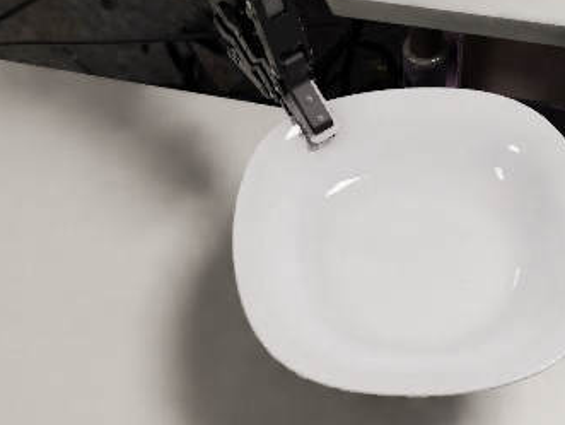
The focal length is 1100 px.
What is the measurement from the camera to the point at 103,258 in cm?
79.9

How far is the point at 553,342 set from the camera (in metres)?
0.59

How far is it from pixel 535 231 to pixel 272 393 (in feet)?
0.67

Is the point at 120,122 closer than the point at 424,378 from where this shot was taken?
No

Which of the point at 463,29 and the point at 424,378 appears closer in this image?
the point at 424,378

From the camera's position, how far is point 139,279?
30.97 inches

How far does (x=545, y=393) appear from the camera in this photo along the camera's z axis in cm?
70.9

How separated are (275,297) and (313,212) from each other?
80 mm

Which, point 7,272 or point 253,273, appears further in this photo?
point 7,272

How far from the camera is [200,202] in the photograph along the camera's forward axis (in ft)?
2.69

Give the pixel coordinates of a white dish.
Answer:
[507,239]

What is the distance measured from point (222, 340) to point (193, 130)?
0.19 meters

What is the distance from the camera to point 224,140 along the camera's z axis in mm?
851

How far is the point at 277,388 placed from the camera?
2.390ft

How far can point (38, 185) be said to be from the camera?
0.84 m

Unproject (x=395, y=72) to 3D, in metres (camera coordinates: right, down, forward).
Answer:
(0.130, -0.161, 1.263)

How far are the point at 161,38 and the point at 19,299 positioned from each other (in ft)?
3.94

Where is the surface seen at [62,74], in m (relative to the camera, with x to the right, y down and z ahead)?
(-0.184, -0.115, 0.907)
